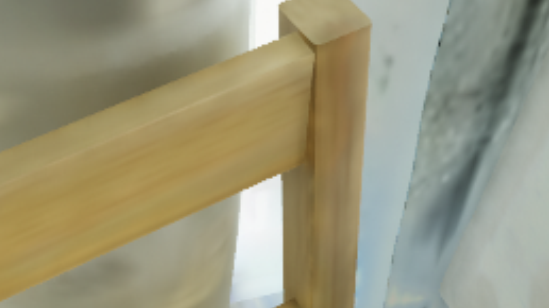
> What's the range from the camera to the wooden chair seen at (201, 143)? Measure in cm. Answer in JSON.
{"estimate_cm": 40.3}
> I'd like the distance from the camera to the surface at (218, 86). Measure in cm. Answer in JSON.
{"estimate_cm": 38.9}
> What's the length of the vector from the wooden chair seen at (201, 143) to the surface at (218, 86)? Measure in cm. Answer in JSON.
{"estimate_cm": 2.5}
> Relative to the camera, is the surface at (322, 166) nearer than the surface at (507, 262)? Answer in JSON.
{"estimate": true}
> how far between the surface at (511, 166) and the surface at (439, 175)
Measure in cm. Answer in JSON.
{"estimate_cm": 4.6}
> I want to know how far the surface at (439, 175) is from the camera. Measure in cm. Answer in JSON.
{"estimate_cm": 70.0}
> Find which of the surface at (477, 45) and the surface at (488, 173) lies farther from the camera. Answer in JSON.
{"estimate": "surface at (488, 173)"}
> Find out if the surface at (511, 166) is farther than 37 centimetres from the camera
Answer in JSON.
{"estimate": true}
